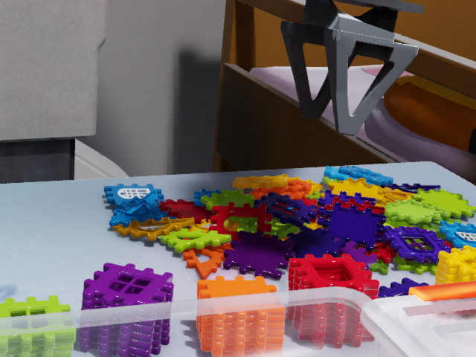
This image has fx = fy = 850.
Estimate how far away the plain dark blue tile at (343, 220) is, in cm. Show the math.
Real span ≈ 5.1 cm
Edges: (324, 213), (377, 232)
Span in pixels = √((377 - 324)² + (232 - 213)²) = 56 px
Depth = focal length × real span / span in pixels = 850 × 5.1 / 56 = 77.4 cm
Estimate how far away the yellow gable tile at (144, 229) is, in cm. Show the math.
Real span ≈ 6.0 cm
Edges: (118, 232), (187, 226)
Span in pixels = √((187 - 118)² + (232 - 226)²) = 69 px
Depth = focal length × real span / span in pixels = 850 × 6.0 / 69 = 73.9 cm
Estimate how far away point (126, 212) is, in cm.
75.7
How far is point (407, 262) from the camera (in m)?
0.734
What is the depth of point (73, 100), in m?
1.063
